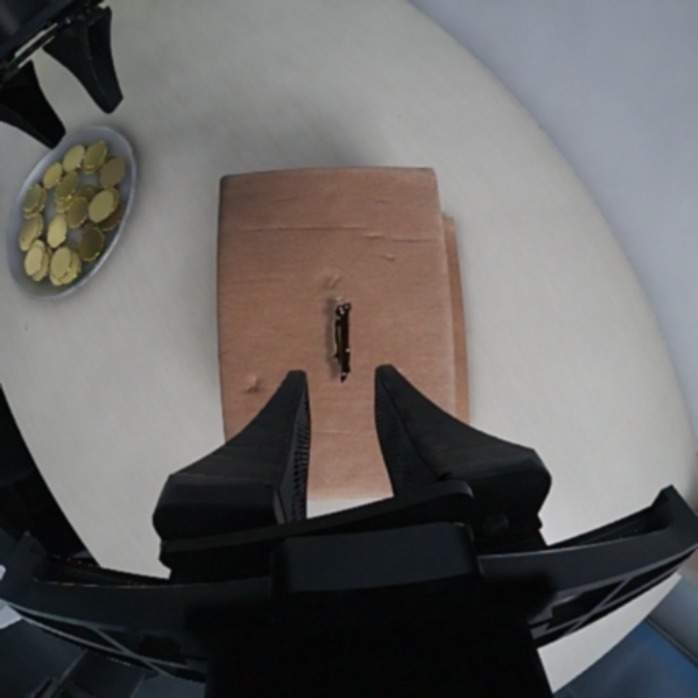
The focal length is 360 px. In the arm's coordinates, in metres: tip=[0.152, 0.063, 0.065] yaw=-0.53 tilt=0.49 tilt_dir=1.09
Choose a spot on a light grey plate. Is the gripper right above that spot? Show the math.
Light grey plate: pixel (11, 250)
Spot straight below the gripper: (340, 370)
Error right in the picture ≈ -0.374 m
Error up in the picture ≈ 0.152 m
Picture right, in the arm's axes = (cos(yaw), sin(yaw)) = (cos(-0.53), sin(-0.53)) = (0.863, -0.506)
Picture up, in the arm's axes = (-sin(yaw), cos(yaw)) = (0.506, 0.863)
Move = error right × picture right + error up × picture up = -0.374 × (0.863, -0.506) + 0.152 × (0.506, 0.863) = (-0.246, 0.320) m
Target = tip + move = (0.152, 0.063) + (-0.246, 0.320) = (-0.094, 0.383) m
Distance to move = √((-0.246)² + 0.320²) = 0.404 m
Lined up (within 0.02 m)? 0.404 ≥ 0.02, so no
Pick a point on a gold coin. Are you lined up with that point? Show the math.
Gold coin: pixel (63, 259)
Spot straight below the gripper: (340, 370)
Error right in the picture ≈ -0.275 m
Error up in the picture ≈ 0.122 m
Picture right, in the arm's axes = (cos(yaw), sin(yaw)) = (cos(-0.53), sin(-0.53)) = (0.863, -0.506)
Picture up, in the arm's axes = (-sin(yaw), cos(yaw)) = (0.506, 0.863)
Move = error right × picture right + error up × picture up = -0.275 × (0.863, -0.506) + 0.122 × (0.506, 0.863) = (-0.176, 0.244) m
Target = tip + move = (0.152, 0.063) + (-0.176, 0.244) = (-0.024, 0.307) m
Distance to move = √((-0.176)² + 0.244²) = 0.301 m
Lined up (within 0.02 m)? 0.301 ≥ 0.02, so no
